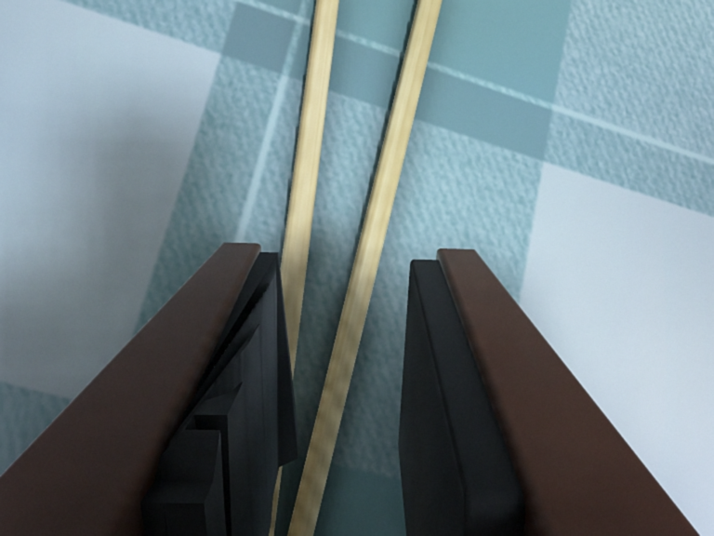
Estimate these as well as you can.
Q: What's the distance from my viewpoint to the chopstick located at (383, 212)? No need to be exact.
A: Around 11 centimetres
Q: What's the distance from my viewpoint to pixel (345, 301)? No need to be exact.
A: Around 11 centimetres
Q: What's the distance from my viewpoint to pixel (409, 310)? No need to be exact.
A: Around 6 centimetres
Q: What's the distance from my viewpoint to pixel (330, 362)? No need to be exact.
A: Around 11 centimetres
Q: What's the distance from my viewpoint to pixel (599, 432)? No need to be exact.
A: Around 3 centimetres
